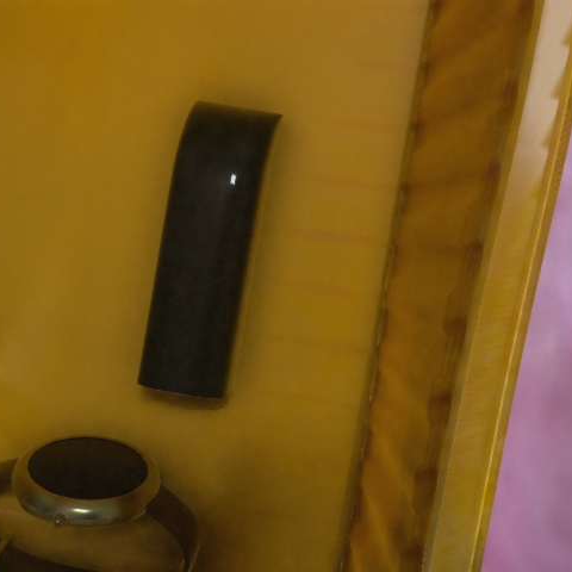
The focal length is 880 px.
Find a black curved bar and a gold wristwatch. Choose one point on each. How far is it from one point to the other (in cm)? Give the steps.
Black curved bar: at (230, 159), depth ~ 20.5 cm
Gold wristwatch: at (107, 482), depth ~ 21.0 cm
Difference in the image plane ~ 8.2 cm
Depth difference = 21.0 - 20.5 = 0.5 cm
Distance = sqrt(difference in the image plane**2 + depth difference**2) = sqrt(8.2**2 + 0.5**2) = 8.2 cm
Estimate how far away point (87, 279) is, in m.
0.231
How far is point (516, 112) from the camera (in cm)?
16.2
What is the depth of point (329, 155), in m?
0.227
